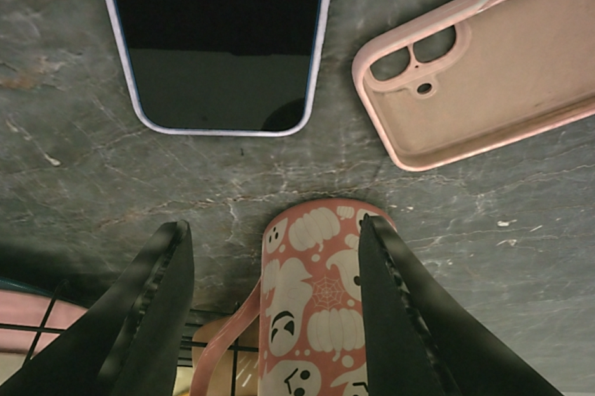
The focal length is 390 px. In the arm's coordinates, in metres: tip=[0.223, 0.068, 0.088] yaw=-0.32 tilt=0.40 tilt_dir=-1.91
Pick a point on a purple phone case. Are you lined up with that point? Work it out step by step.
Purple phone case: at (120, 40)
Spot straight below the gripper: (275, 86)
Gap right in the image ≈ -0.057 m
Gap up in the image ≈ 0.021 m
Image right, in the arm's axes = (cos(yaw), sin(yaw)) = (cos(-0.32), sin(-0.32)) = (0.949, -0.315)
Image up, in the arm's axes = (-sin(yaw), cos(yaw)) = (0.315, 0.949)
Move = gap right × image right + gap up × image up = -0.057 × (0.949, -0.315) + 0.021 × (0.315, 0.949) = (-0.047, 0.038) m
New position = tip + move = (0.223, 0.068) + (-0.047, 0.038) = (0.176, 0.106) m
Length of the move = √((-0.047)² + 0.038²) = 0.060 m
Lined up (within 0.02 m)? 0.060 ≥ 0.02, so no
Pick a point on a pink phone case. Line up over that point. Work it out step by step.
Pink phone case: at (527, 46)
Spot straight below the gripper: (275, 86)
Gap right in the image ≈ 0.098 m
Gap up in the image ≈ 0.013 m
Image right, in the arm's axes = (cos(yaw), sin(yaw)) = (cos(-0.32), sin(-0.32)) = (0.949, -0.315)
Image up, in the arm's axes = (-sin(yaw), cos(yaw)) = (0.315, 0.949)
Move = gap right × image right + gap up × image up = 0.098 × (0.949, -0.315) + 0.013 × (0.315, 0.949) = (0.097, -0.019) m
New position = tip + move = (0.223, 0.068) + (0.097, -0.019) = (0.320, 0.049) m
Length of the move = √(0.097² + (-0.019)²) = 0.099 m
Lined up already (within 0.02 m)? 0.099 ≥ 0.02, so no
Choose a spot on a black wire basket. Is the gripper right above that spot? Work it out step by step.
Black wire basket: at (25, 327)
Spot straight below the gripper: (275, 86)
Gap right in the image ≈ -0.143 m
Gap up in the image ≈ -0.131 m
Image right, in the arm's axes = (cos(yaw), sin(yaw)) = (cos(-0.32), sin(-0.32)) = (0.949, -0.315)
Image up, in the arm's axes = (-sin(yaw), cos(yaw)) = (0.315, 0.949)
Move = gap right × image right + gap up × image up = -0.143 × (0.949, -0.315) + (-0.131) × (0.315, 0.949) = (-0.177, -0.079) m
New position = tip + move = (0.223, 0.068) + (-0.177, -0.079) = (0.046, -0.011) m
Length of the move = √((-0.177)² + (-0.079)²) = 0.194 m
Lined up (within 0.02 m)? 0.194 ≥ 0.02, so no
